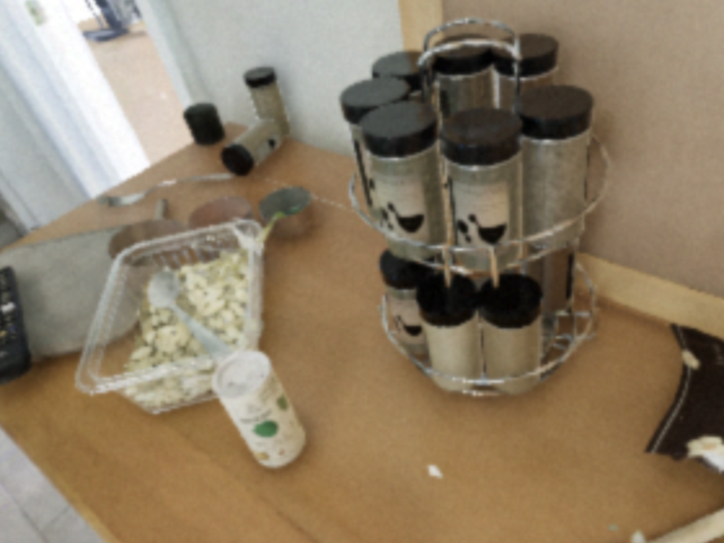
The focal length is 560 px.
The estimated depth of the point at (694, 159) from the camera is 14.6 inches.
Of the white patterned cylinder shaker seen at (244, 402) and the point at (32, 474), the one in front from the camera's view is the white patterned cylinder shaker seen at (244, 402).
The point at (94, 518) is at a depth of 17.4 inches.
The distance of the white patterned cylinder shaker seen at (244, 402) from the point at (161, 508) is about 4.9 inches.
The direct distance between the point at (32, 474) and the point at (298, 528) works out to 59.4 inches.
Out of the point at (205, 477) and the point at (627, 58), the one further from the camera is the point at (205, 477).
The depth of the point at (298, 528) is 15.7 inches.
